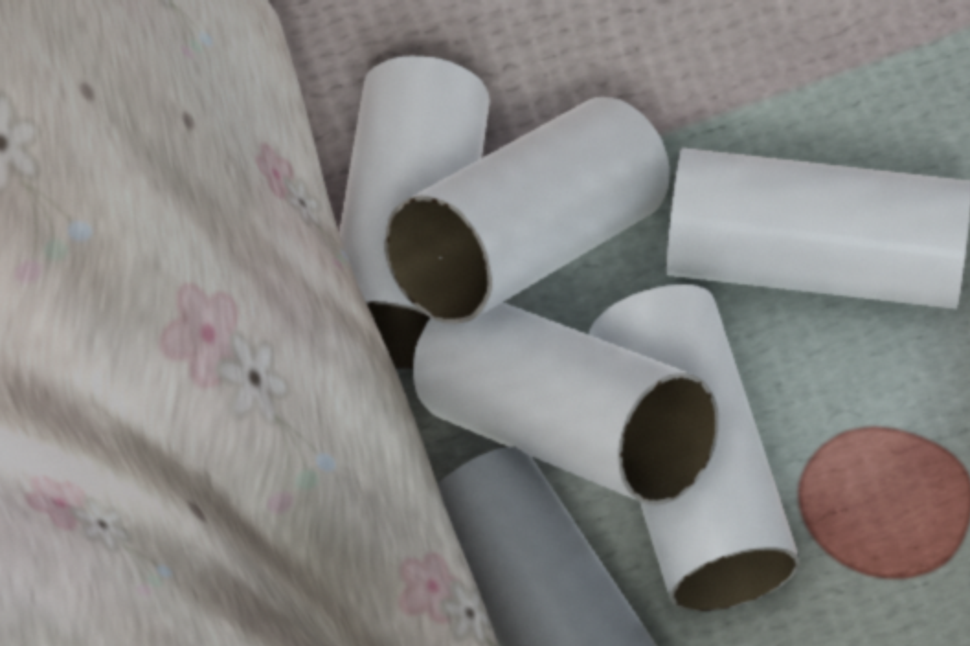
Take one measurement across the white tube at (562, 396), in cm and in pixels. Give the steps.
Real size: about 10.7 cm
Opposite edges: (419, 339), (712, 456)
Apparent size = sqrt((712 - 419)^2 + (456 - 339)^2) = 315 px
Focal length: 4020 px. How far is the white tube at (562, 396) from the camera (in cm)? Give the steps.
Depth = focal length * real size / apparent size = 4020 * 10.7 / 315 = 136.6 cm
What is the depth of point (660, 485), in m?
1.264
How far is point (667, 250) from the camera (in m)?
1.322
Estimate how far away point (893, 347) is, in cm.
134.2
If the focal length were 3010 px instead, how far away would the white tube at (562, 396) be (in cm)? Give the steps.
Depth = focal length * real size / apparent size = 3010 * 10.7 / 315 = 102.2 cm
